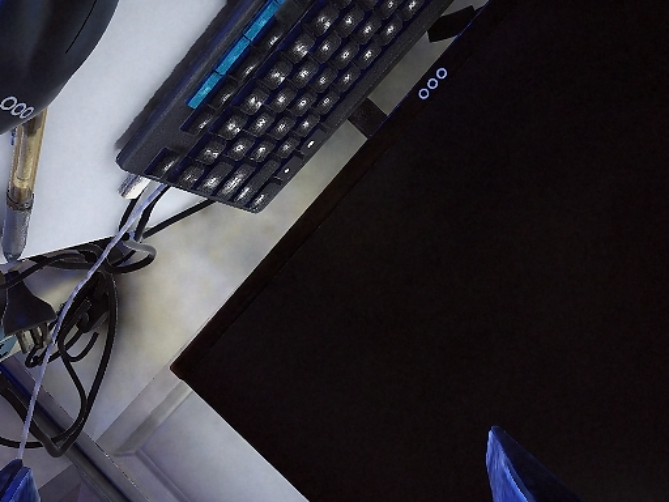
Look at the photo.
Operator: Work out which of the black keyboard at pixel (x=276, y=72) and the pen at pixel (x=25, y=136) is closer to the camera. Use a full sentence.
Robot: In the depth comparison of the black keyboard at pixel (x=276, y=72) and the pen at pixel (x=25, y=136), the closer one is the pen.
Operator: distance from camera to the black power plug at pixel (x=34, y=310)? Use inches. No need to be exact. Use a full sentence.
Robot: The black power plug at pixel (x=34, y=310) appears at a camera distance of 17 inches.
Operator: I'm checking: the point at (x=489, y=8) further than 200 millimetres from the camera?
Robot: yep
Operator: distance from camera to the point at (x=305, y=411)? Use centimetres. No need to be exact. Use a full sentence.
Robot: The distance between the lens and the point at (x=305, y=411) is 43 centimetres.
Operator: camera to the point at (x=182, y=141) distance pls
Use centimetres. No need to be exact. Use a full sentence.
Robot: From where the picture was taken, the point at (x=182, y=141) is about 33 centimetres away.
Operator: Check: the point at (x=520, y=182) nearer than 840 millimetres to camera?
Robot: yep
